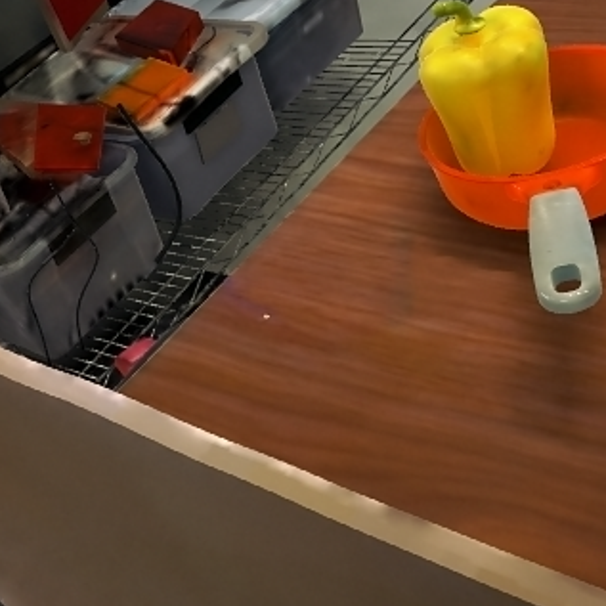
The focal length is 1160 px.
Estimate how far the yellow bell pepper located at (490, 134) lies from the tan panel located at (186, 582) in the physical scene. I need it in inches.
10.3 inches.
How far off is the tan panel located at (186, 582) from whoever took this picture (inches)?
8.2 inches.
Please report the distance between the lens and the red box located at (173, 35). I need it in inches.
68.6 inches.
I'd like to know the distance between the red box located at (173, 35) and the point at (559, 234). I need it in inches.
57.6 inches.
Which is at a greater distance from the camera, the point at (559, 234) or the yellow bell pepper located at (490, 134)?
The yellow bell pepper located at (490, 134).
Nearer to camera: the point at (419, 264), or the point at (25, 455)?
The point at (25, 455).
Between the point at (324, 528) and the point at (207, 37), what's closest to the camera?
The point at (324, 528).
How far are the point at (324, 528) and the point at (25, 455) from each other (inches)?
3.3 inches.
